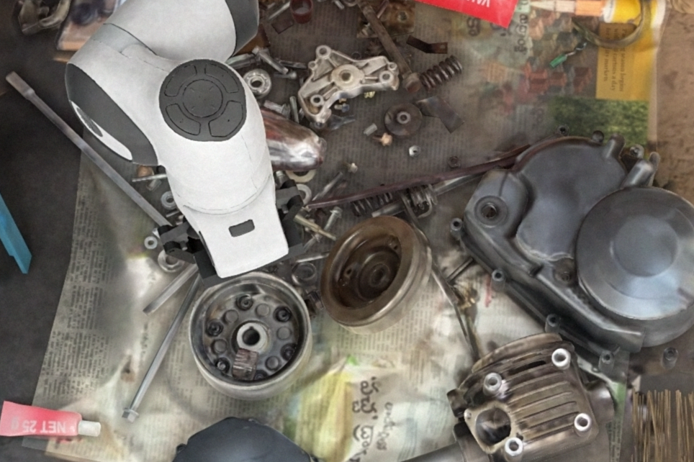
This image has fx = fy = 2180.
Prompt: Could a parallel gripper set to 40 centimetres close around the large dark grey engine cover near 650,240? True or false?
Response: true

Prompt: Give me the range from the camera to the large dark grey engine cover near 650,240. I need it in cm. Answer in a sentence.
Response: Relative to the camera, the large dark grey engine cover near 650,240 sits at a depth of 198 centimetres.

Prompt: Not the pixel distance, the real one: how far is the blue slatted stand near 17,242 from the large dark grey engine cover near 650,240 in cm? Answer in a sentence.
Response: The distance of the blue slatted stand near 17,242 from the large dark grey engine cover near 650,240 is about 58 centimetres.

